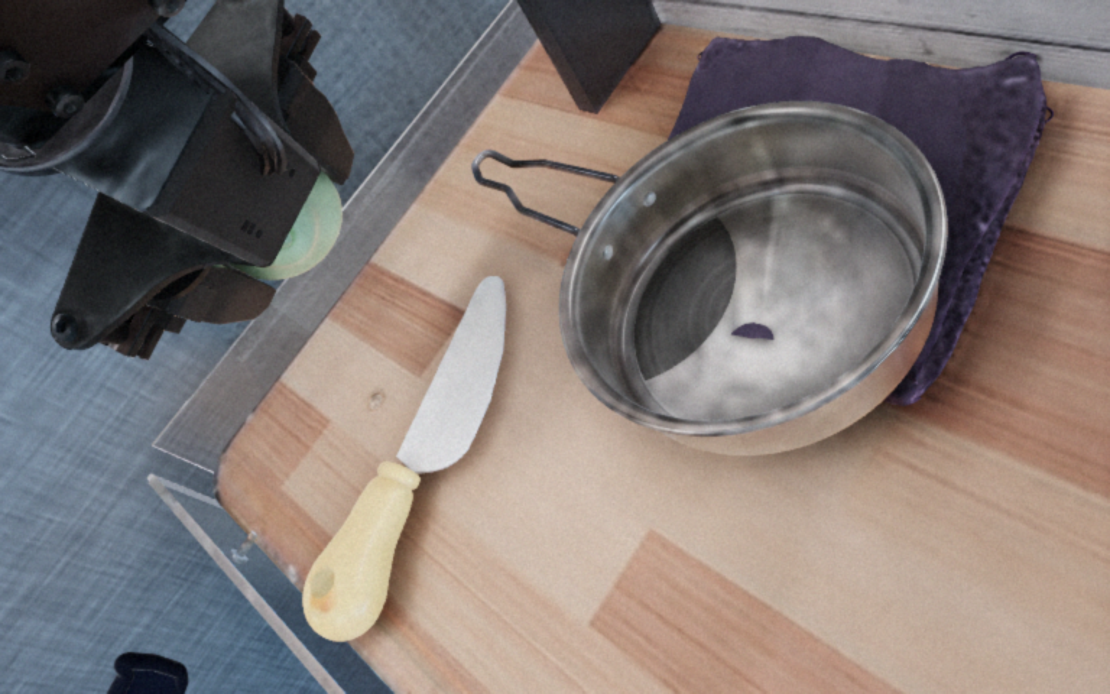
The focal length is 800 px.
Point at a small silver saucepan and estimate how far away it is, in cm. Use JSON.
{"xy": [840, 185], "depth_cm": 22.6}
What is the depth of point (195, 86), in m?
0.145
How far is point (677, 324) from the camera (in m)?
0.233
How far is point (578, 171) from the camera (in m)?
0.241
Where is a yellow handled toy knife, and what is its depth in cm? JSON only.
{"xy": [455, 385], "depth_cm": 27.0}
